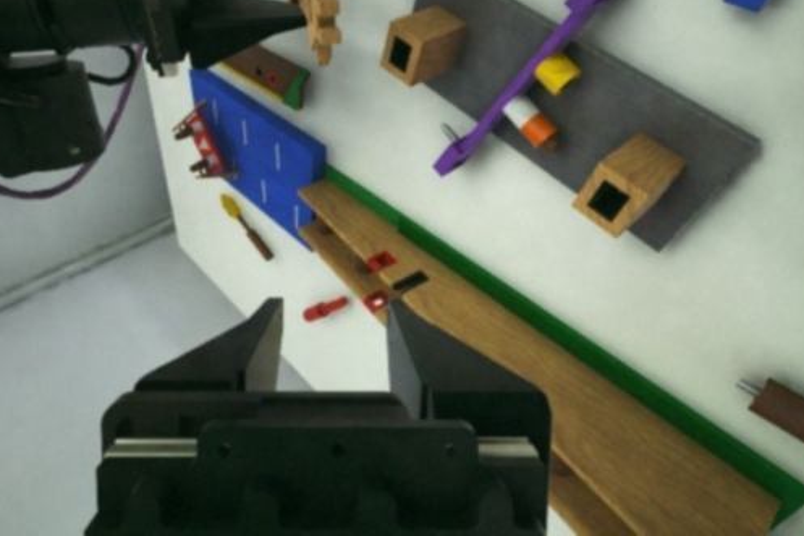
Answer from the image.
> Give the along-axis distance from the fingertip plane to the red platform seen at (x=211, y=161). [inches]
Around 16.2 inches forward.
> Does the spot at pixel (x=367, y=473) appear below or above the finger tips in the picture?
The spot at pixel (x=367, y=473) appears below the finger tips in the picture.
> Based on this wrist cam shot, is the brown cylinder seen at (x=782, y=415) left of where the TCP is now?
no
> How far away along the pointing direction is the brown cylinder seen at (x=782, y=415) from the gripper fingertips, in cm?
7.6 centimeters ahead.
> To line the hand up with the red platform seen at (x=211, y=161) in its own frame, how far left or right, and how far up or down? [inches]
It's 5.3 inches left and 2.6 inches up.
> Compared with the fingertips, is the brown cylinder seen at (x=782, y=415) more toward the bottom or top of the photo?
The brown cylinder seen at (x=782, y=415) is closer to the bottom edge than the fingertips.
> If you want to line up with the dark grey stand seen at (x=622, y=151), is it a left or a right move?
Right, I think.
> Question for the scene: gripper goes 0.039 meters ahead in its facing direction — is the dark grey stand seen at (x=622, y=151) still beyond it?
yes
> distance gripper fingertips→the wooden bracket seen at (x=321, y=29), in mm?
Around 153 millimeters, I'd say.
